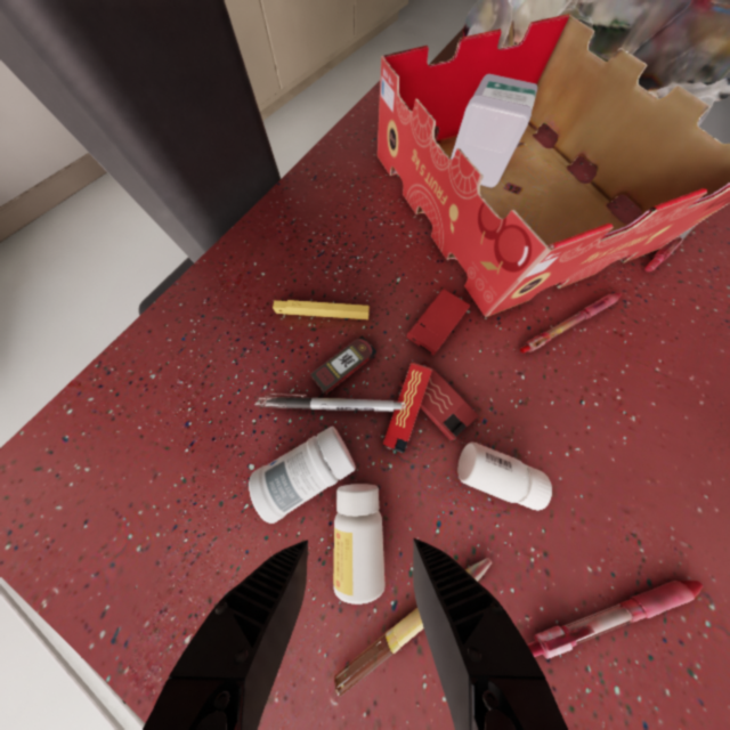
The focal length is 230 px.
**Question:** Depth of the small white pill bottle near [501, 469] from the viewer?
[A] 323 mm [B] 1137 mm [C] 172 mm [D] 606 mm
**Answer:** [C]

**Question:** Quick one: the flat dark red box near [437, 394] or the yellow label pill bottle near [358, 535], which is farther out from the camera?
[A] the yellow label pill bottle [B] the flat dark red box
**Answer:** [B]

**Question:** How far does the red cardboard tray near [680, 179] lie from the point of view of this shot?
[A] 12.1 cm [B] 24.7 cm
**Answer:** [B]

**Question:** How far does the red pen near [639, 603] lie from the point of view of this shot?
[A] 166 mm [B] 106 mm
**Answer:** [A]

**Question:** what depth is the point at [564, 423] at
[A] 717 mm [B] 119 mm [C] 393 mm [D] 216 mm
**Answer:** [D]

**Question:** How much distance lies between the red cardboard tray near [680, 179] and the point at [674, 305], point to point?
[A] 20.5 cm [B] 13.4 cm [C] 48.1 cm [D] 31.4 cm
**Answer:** [B]

